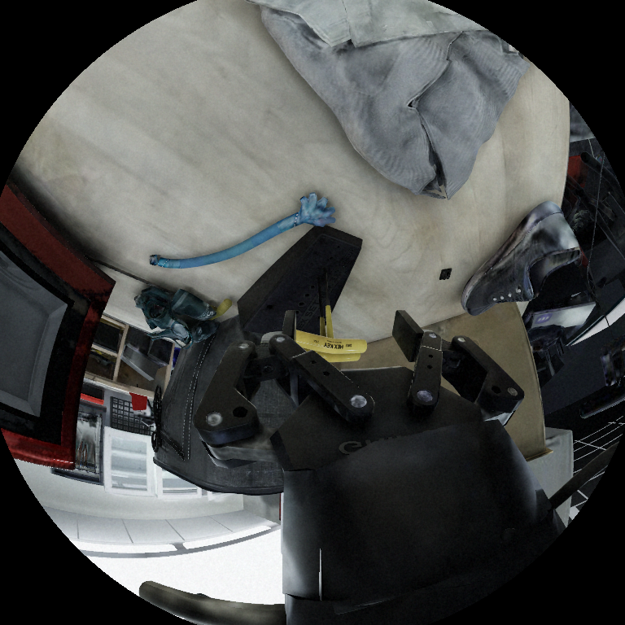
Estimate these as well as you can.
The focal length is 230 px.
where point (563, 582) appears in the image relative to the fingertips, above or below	below
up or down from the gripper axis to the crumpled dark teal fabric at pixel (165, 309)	down
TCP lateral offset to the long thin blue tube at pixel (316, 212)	19 millimeters left
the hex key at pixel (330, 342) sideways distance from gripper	7 millimeters left
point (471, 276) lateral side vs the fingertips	right
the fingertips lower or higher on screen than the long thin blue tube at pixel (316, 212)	lower
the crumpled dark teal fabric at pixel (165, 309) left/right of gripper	left
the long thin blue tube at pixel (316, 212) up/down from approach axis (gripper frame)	75 millimeters up
